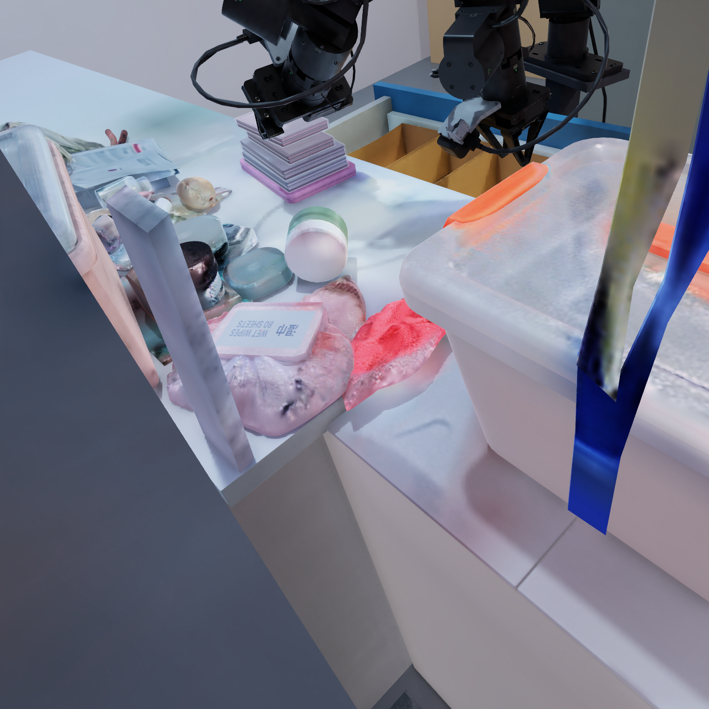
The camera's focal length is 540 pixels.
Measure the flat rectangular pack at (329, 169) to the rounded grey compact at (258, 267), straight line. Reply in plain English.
I get 8.7 inches.

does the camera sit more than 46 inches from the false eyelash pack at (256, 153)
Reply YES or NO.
NO

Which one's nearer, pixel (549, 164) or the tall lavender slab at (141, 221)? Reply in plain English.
The tall lavender slab at (141, 221) is closest.

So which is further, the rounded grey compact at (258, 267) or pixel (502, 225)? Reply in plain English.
I think the rounded grey compact at (258, 267).

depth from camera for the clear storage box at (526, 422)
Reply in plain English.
The clear storage box at (526, 422) sits about 13.2 inches away.

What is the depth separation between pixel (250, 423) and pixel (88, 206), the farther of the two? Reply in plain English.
The gap is 15.0 inches.

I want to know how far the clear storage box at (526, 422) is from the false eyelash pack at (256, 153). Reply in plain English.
22.9 inches

